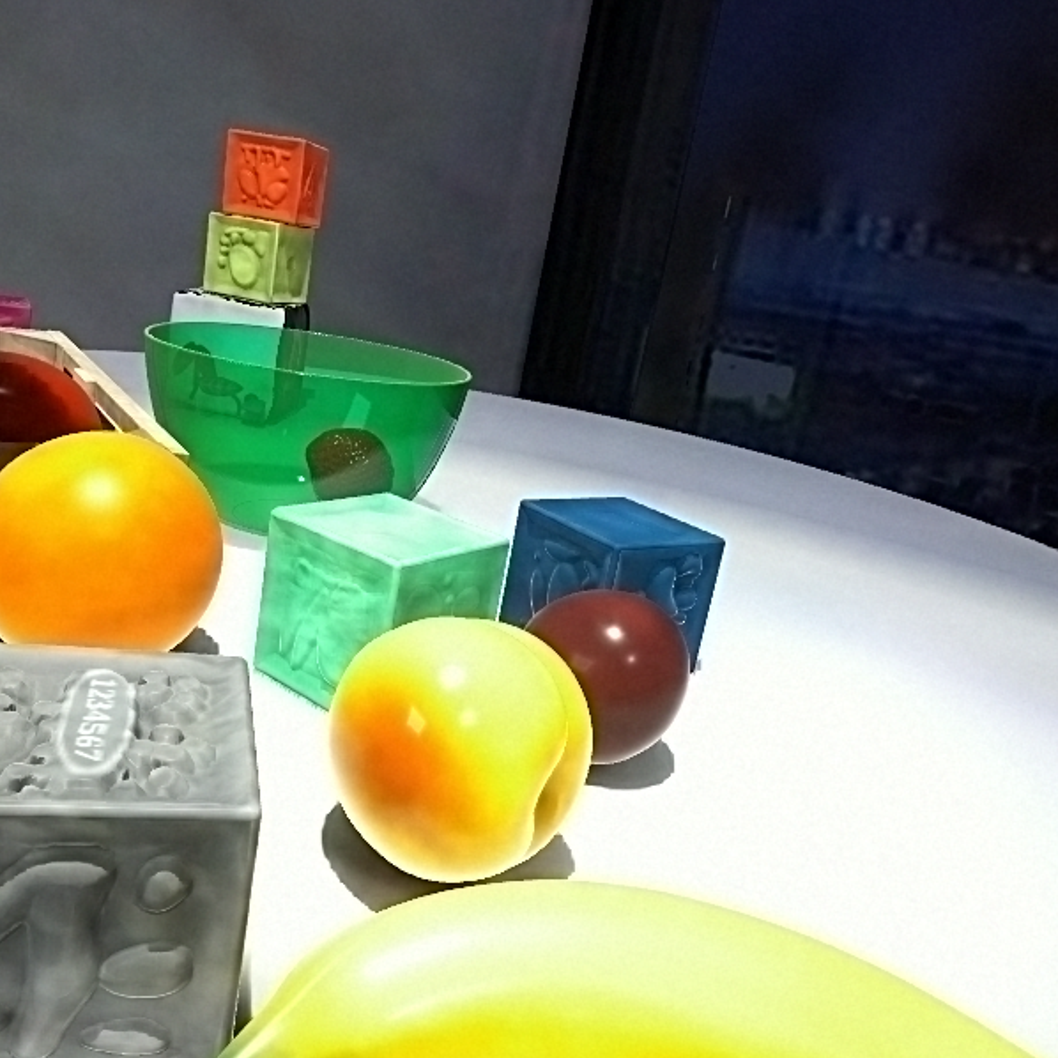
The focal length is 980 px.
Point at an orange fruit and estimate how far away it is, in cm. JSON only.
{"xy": [133, 540], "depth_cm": 26.2}
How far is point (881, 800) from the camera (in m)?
0.295
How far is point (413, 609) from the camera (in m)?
0.281
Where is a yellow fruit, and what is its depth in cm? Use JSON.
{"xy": [487, 705], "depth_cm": 19.8}
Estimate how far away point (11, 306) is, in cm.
66.5
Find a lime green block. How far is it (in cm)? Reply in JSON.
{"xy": [264, 250], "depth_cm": 66.0}
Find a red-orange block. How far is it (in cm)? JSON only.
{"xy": [280, 174], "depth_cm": 64.9}
